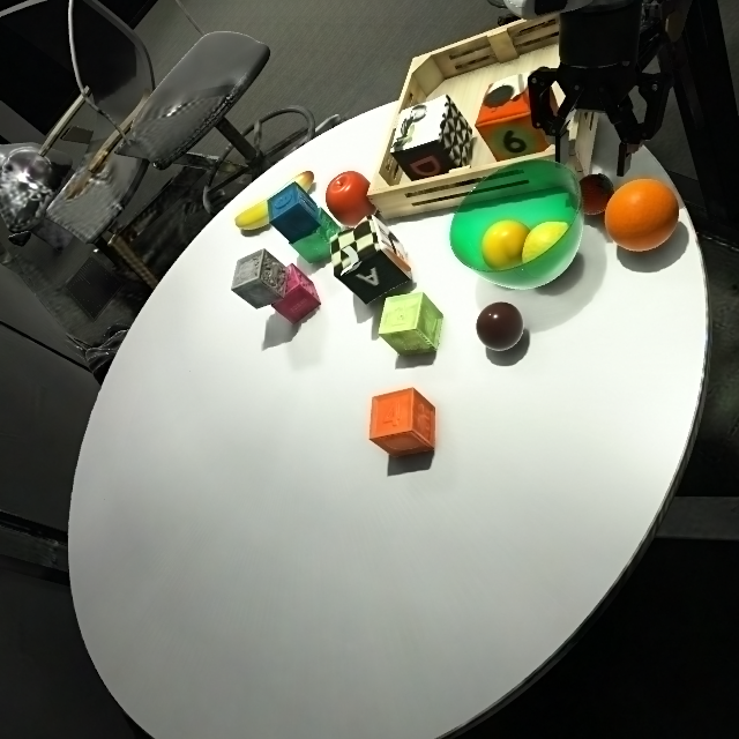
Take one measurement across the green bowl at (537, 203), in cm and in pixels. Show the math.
Actual span ≈ 15.3 cm
Edge pixels: (451, 224), (583, 224)
Span in pixels = 583 - 451 = 132 px
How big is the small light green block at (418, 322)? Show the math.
Actual span ≈ 8.0 cm
Edge pixels: (380, 327), (442, 319)
Span in pixels = √((442 - 380)² + (327 - 319)²) = 63 px
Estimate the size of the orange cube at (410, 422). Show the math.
Actual span ≈ 7.5 cm
Edge pixels: (370, 422), (435, 422)
Span in pixels = 435 - 370 = 65 px
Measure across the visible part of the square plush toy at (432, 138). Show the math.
Actual span ≈ 12.2 cm
Edge pixels: (390, 154), (469, 125)
Span in pixels = √((469 - 390)² + (154 - 125)²) = 84 px
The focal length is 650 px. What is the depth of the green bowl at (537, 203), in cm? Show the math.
Depth = focal length · actual span / span in pixels = 650 · 15.3 / 132 = 75.3 cm
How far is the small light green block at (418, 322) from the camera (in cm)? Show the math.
Depth = focal length · actual span / span in pixels = 650 · 8.0 / 63 = 82.5 cm
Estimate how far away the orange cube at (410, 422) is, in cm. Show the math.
Depth = focal length · actual span / span in pixels = 650 · 7.5 / 65 = 75.0 cm
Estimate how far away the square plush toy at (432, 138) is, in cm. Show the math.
Depth = focal length · actual span / span in pixels = 650 · 12.2 / 84 = 94.4 cm
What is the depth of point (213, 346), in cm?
105.2
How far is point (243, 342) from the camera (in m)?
1.01
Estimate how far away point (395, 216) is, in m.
0.95
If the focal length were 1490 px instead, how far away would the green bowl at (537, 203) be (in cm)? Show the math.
Depth = focal length · actual span / span in pixels = 1490 · 15.3 / 132 = 172.7 cm
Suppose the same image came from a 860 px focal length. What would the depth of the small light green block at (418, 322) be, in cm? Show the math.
Depth = focal length · actual span / span in pixels = 860 · 8.0 / 63 = 109.2 cm
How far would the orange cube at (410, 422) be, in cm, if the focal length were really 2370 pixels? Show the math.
Depth = focal length · actual span / span in pixels = 2370 · 7.5 / 65 = 273.5 cm
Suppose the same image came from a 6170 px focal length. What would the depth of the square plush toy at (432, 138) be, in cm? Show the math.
Depth = focal length · actual span / span in pixels = 6170 · 12.2 / 84 = 896.1 cm
